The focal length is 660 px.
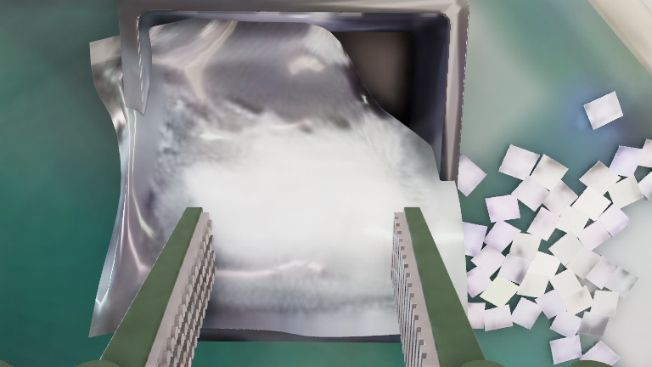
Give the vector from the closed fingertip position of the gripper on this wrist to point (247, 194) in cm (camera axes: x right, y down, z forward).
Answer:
(-2.0, -1.4, 2.4)

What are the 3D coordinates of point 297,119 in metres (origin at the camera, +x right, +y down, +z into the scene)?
(-0.010, -0.023, 0.237)

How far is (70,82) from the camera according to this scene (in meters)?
0.277

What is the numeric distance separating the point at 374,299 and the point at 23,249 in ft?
0.588

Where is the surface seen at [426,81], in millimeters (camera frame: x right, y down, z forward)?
(37, -38, 244)

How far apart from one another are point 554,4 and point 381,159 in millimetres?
104

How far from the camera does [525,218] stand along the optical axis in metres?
0.294

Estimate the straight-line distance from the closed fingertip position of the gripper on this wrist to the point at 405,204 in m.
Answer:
0.039

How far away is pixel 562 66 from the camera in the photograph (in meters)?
0.275

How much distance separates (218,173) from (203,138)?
1.5cm

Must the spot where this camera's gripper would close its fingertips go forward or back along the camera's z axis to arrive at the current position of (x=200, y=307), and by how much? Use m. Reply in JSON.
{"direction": "back", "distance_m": 0.024}

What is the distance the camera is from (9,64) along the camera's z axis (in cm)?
27.5

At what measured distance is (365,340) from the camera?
0.241m

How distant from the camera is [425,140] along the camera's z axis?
0.246 meters

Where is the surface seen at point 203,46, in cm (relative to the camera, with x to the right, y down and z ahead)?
(-4.3, -4.8, 23.1)

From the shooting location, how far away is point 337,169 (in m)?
0.224

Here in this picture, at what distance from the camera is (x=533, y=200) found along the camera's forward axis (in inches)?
11.41

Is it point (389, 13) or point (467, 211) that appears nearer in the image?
point (389, 13)

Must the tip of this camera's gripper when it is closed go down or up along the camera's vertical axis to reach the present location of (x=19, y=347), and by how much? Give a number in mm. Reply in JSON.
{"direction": "down", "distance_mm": 60}

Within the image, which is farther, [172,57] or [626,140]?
[626,140]

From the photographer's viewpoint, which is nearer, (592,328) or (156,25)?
(156,25)

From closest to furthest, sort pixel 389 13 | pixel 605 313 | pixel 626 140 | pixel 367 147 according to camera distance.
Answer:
pixel 389 13, pixel 367 147, pixel 626 140, pixel 605 313

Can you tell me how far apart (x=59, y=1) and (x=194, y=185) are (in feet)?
0.360

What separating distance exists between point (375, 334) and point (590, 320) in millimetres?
152

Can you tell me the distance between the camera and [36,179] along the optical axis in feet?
0.947

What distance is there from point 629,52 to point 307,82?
138 millimetres

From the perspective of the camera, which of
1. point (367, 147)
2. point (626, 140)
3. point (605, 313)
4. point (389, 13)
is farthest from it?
point (605, 313)
